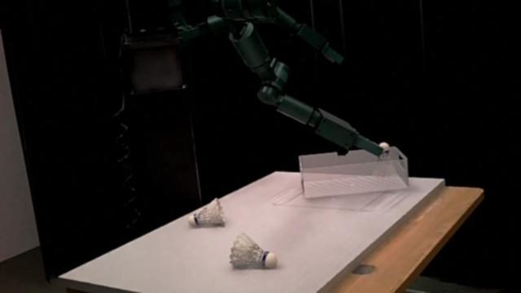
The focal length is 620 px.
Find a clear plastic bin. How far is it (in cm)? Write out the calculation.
Location: (375, 174)
Edge pixels: (301, 177), (407, 167)
Size in pixels = √((407 - 301)² + (177 - 167)²) = 106 px
Physical size ≈ 25.5 cm
Distance from the camera = focal length × physical size / size in pixels = 620 × 25.5 / 106 = 149.2 cm
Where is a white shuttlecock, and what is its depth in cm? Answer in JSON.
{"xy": [216, 217], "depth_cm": 136.8}
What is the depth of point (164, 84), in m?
1.535
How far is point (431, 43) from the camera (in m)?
2.363
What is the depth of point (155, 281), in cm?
110.4
